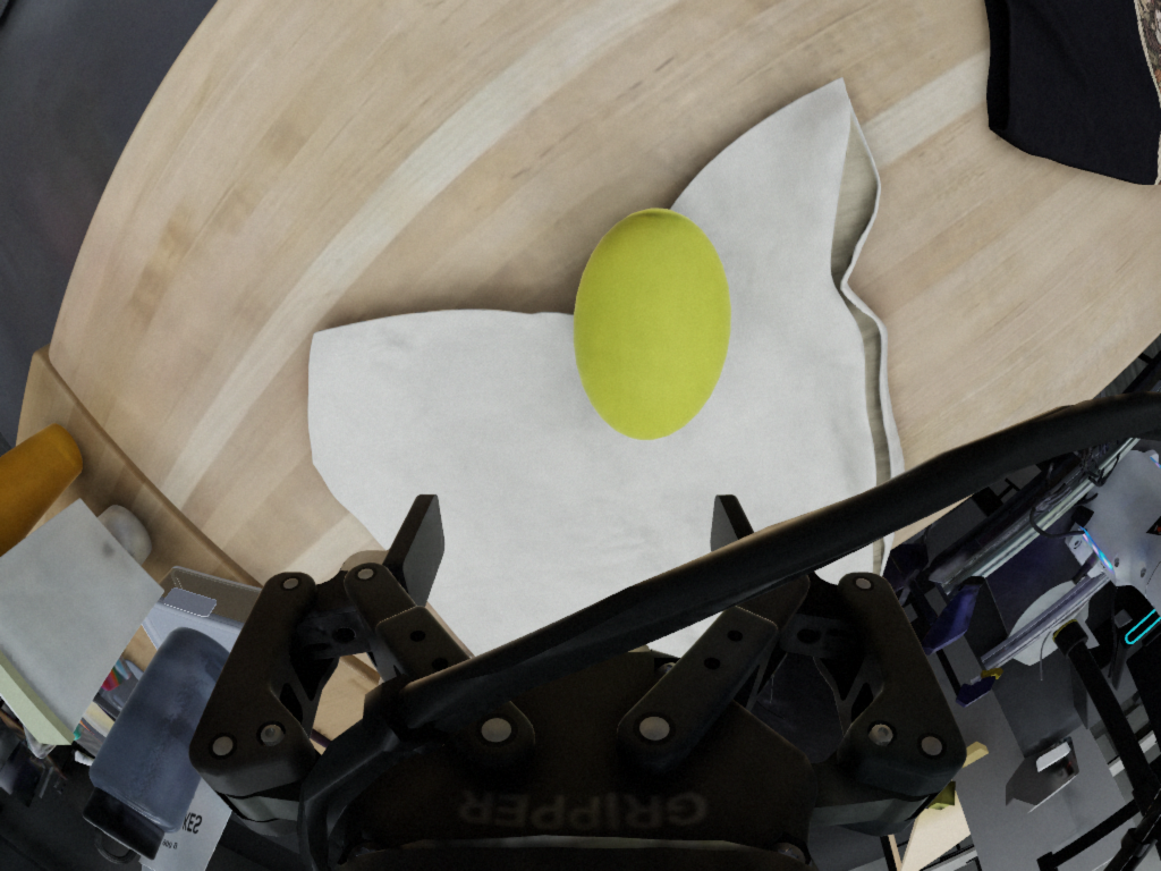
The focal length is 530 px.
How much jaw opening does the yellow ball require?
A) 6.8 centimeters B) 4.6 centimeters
A)
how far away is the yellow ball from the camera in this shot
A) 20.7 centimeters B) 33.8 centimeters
A)
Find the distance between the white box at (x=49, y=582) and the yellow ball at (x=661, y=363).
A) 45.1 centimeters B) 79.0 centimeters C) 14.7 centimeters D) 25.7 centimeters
A)
